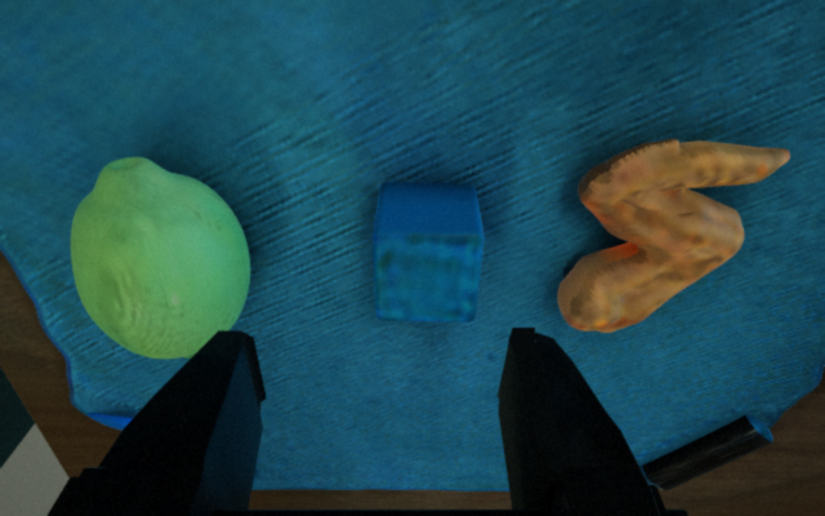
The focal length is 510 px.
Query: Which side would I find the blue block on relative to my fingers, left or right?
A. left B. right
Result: B
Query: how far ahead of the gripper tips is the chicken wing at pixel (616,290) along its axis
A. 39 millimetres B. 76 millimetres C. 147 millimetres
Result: A
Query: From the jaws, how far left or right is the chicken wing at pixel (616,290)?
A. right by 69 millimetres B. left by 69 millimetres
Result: A
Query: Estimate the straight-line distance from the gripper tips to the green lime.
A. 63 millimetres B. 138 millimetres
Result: A
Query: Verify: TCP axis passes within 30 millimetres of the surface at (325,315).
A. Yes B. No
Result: B
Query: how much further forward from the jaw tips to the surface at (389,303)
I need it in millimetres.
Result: 27 millimetres
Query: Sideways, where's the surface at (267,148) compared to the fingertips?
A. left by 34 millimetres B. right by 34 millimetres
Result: A
